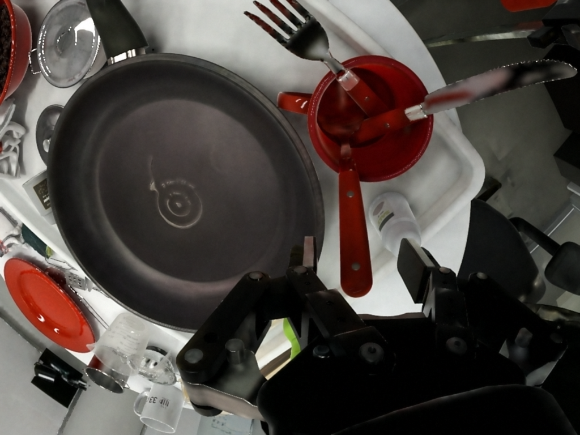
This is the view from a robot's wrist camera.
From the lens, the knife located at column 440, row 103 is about 0.168 m away.
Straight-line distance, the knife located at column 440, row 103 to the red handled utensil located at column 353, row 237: 0.109 m.
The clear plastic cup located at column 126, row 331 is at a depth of 0.377 m.
